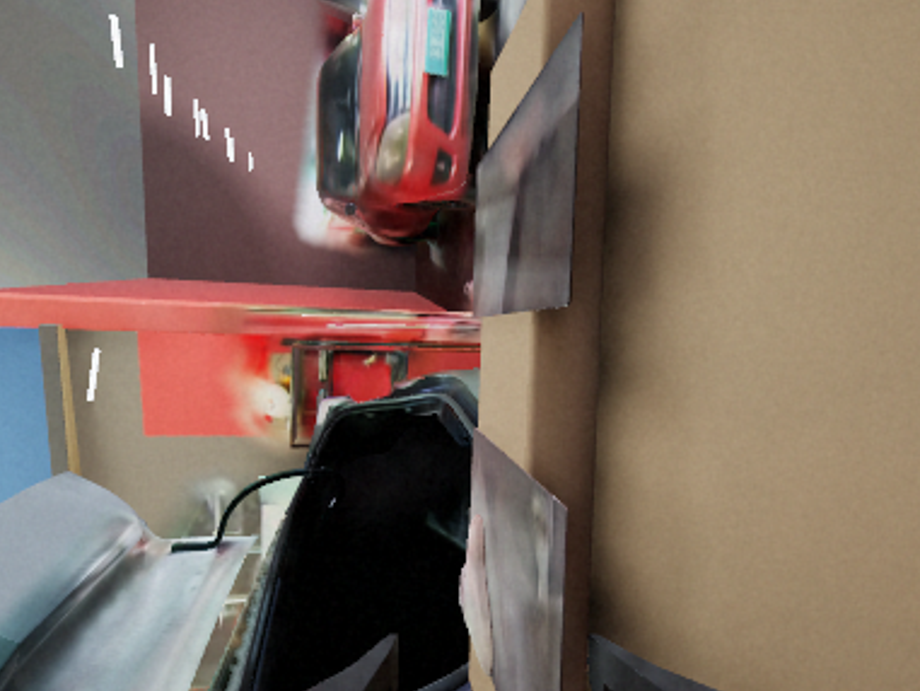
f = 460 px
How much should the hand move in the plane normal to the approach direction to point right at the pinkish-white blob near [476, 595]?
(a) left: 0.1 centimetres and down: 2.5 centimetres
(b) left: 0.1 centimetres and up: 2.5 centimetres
a
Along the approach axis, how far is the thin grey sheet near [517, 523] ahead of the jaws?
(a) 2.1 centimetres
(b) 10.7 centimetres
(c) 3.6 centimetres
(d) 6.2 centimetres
c
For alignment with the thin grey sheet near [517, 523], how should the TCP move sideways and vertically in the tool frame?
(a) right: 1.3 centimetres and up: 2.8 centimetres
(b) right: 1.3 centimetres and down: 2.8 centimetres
a
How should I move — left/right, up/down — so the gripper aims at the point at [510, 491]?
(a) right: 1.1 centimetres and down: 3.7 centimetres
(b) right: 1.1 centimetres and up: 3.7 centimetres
b
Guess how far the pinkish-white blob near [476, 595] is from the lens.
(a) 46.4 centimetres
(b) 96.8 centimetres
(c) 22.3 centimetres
c
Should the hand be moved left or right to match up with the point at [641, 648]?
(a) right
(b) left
a
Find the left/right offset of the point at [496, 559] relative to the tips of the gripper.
Right: 0.7 centimetres
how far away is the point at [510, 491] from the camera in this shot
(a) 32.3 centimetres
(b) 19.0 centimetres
b
